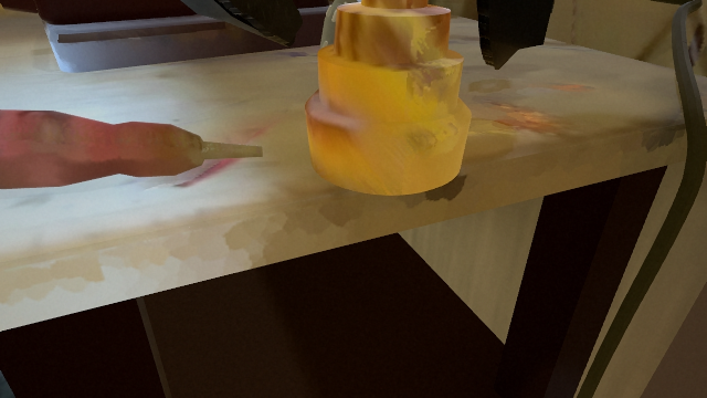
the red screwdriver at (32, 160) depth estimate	0.124 m
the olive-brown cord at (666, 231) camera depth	0.194 m
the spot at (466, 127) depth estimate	0.138 m
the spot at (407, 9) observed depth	0.124 m
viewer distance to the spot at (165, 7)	0.270 m
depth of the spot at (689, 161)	0.182 m
